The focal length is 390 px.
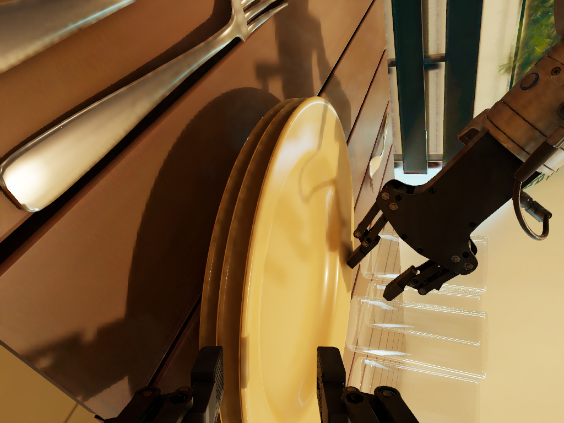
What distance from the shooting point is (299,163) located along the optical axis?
238 millimetres

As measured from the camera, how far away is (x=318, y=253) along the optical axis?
1.018 ft

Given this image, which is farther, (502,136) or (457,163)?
(457,163)

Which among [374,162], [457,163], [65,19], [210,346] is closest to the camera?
[65,19]

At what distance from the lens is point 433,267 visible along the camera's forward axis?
30.5 centimetres

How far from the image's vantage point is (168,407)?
10.6 centimetres

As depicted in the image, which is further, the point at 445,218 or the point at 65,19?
the point at 445,218

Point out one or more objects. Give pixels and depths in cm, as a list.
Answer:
- silver fork [23, 179]: 10.7 cm

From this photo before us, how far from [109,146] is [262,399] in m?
0.124

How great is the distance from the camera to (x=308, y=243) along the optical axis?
0.281 m

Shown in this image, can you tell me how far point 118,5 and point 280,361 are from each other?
20.0 cm

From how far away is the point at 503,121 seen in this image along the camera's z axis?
0.795ft

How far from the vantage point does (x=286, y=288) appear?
9.34 inches

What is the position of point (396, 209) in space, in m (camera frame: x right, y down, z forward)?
(0.088, -0.002, 0.298)

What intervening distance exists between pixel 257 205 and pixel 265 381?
11.6 centimetres

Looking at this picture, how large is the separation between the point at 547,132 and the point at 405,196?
3.80 inches

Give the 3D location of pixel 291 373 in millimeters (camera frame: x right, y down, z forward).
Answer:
(6, 108, 258)

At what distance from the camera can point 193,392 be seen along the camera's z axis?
0.387ft
